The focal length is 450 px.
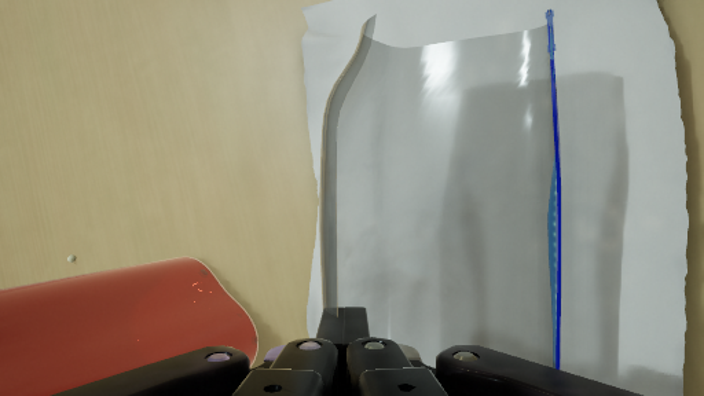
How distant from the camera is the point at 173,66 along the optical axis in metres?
0.257

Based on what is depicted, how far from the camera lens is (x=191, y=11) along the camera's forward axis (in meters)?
0.250

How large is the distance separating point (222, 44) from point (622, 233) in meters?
0.210

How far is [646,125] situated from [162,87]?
0.241 m

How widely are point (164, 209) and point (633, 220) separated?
234mm

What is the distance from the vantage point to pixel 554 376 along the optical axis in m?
0.080

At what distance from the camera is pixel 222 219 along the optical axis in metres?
0.244

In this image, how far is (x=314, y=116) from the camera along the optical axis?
214 millimetres

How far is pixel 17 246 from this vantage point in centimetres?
32.0

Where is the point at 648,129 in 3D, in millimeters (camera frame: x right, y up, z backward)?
(102, 23, -154)

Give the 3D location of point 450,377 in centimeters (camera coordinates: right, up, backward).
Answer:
(1.9, -3.5, -8.6)

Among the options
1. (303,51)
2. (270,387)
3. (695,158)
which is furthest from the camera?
(303,51)

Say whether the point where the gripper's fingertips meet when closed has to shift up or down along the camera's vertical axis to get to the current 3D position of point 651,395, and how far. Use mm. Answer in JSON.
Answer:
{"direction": "down", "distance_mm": 22}

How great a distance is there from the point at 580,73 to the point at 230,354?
6.05 inches

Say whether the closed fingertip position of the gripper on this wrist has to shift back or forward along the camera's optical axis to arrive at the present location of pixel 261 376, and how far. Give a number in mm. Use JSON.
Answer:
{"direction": "back", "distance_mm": 70}

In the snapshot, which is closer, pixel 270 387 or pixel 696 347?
pixel 270 387

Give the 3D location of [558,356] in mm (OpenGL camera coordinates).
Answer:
(61, -47, -131)

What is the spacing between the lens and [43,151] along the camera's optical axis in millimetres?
306

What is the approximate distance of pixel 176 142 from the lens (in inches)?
10.10

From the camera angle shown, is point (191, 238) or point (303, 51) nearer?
point (303, 51)

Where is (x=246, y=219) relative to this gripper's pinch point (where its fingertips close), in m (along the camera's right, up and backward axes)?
(-0.054, 0.033, -0.096)

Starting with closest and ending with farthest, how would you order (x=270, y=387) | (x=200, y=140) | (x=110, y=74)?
(x=270, y=387), (x=200, y=140), (x=110, y=74)

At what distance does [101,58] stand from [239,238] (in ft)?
0.503

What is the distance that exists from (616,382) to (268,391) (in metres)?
0.143

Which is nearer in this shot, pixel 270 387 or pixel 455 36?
pixel 270 387

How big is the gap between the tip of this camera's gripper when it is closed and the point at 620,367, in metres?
0.099

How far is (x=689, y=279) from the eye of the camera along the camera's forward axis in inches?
6.26
